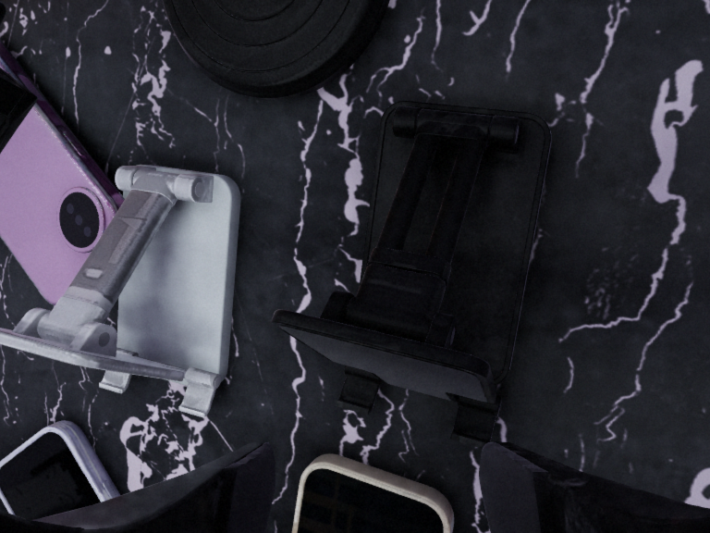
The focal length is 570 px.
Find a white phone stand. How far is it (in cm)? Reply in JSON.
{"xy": [161, 216], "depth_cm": 25.9}
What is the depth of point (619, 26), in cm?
21.7
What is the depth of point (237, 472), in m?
0.101
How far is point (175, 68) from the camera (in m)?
0.284
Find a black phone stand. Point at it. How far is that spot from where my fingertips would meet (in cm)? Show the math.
Where the fingertips would meet: at (380, 430), depth: about 13.1 cm
Black phone stand: at (483, 159), depth: about 23.3 cm
Forward = object depth - fingertip depth = 23.3 - 13.1 = 10.2 cm
Right of the fingertips: about 4.3 cm
Down from the fingertips: about -8.2 cm
Distance = sqrt(forward^2 + right^2 + down^2) = sqrt(10.2^2 + 4.3^2 + (-8.2)^2) = 13.8 cm
